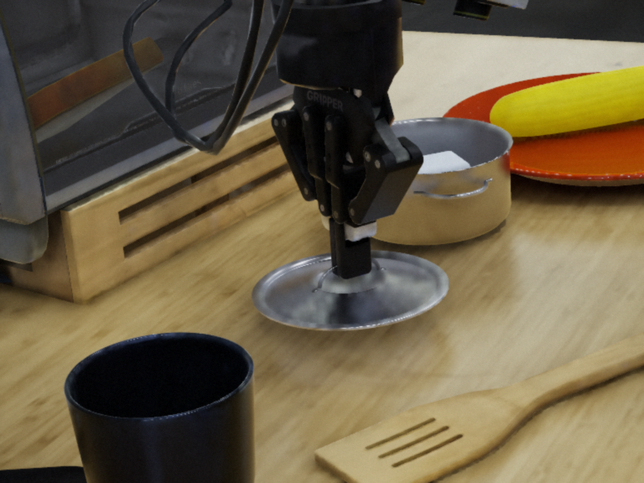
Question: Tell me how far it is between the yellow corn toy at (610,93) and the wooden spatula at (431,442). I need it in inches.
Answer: about 20.1 inches

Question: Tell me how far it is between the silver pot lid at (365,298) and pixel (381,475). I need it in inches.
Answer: about 6.7 inches

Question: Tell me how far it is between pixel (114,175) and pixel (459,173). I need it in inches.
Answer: about 9.0 inches

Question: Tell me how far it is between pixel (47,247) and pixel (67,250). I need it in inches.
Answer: about 0.7 inches

